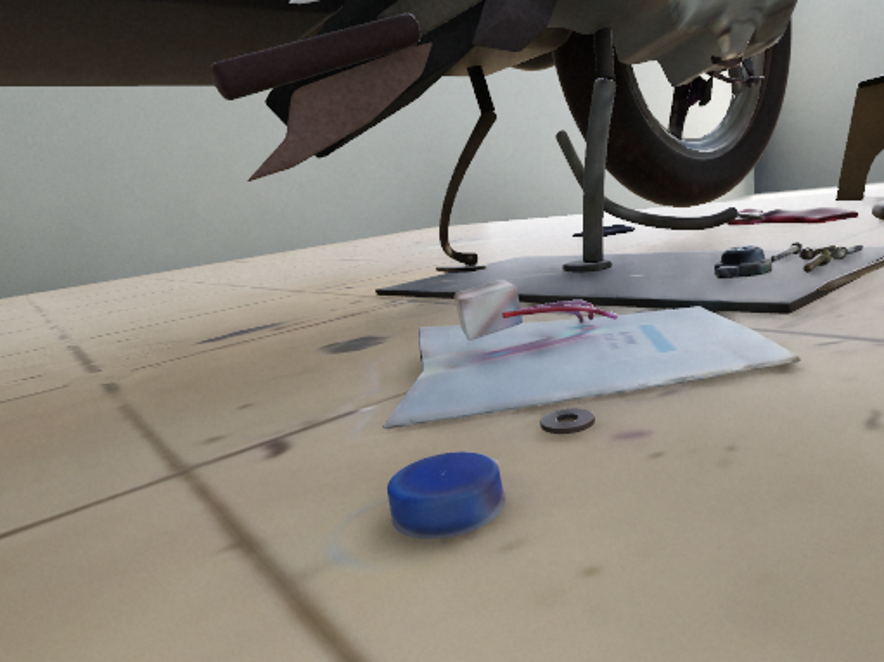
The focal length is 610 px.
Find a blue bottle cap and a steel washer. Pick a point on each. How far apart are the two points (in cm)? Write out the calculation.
Blue bottle cap: pixel (426, 502), depth ≈ 18.3 cm
Steel washer: pixel (566, 427), depth ≈ 25.0 cm
Difference in the image plane ≈ 5.0 cm
Depth difference = 25.0 - 18.3 = 6.7 cm
Straight-line distance = sqrt(difference in the image plane^2 + depth difference^2) = sqrt(5.0^2 + 6.7^2) = 8.4 cm
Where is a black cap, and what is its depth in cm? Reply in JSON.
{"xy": [739, 258], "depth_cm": 50.0}
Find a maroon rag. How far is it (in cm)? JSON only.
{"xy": [841, 213], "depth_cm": 86.3}
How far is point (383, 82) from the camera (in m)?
0.441
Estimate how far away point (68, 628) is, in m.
0.167
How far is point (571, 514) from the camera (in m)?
0.190
